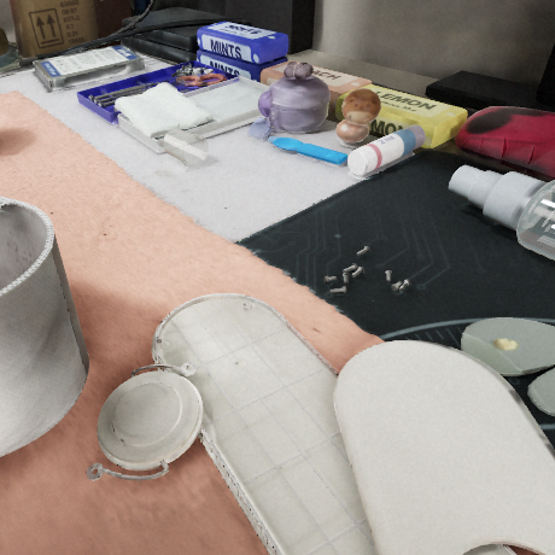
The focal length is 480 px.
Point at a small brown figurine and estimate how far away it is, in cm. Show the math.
Pixel: (348, 130)
Edges: (342, 110), (372, 120)
Size in pixels = sqrt((372 - 342)**2 + (120 - 110)**2) = 32 px
Actual size ~ 2.0 cm
Distance from the camera = focal length * actual size / size in pixels = 480 * 2.0 / 32 = 30.0 cm
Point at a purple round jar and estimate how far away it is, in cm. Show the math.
Pixel: (284, 100)
Edges: (268, 89), (313, 128)
Size in pixels = sqrt((313 - 268)**2 + (128 - 89)**2) = 60 px
Actual size ~ 4.2 cm
Distance from the camera = focal length * actual size / size in pixels = 480 * 4.2 / 60 = 33.6 cm
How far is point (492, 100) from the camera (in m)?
0.344
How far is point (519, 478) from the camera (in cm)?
13.5
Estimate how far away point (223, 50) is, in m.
0.430
